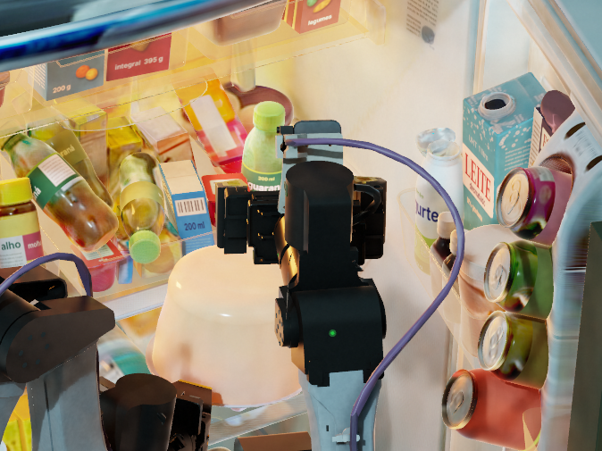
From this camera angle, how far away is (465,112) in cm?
300.1

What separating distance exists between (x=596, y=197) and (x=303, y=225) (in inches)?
10.92

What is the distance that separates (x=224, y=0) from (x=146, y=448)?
432 mm

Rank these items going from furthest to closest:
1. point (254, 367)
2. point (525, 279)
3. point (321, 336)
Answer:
point (254, 367) → point (525, 279) → point (321, 336)

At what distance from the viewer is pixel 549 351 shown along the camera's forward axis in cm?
284.3

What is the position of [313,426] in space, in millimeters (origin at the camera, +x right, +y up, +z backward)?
(11, -165, -2627)

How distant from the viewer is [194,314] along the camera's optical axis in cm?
307.6

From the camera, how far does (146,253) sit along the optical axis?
3189 millimetres

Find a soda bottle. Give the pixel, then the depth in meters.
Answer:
(100, 227), 3.176 meters

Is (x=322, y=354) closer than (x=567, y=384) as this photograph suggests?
Yes

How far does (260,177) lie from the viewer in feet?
10.725

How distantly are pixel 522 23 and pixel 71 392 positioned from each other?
546 millimetres

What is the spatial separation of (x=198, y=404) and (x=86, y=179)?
1.165 ft

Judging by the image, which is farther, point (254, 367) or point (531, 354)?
point (254, 367)

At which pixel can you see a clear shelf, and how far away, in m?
(152,89), 3.109 m

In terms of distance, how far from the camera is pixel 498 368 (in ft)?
9.384

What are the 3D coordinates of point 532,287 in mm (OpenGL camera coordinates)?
(204, -54, -2809)

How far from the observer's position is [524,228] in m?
2.778

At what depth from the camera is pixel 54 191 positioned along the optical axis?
10.445 feet
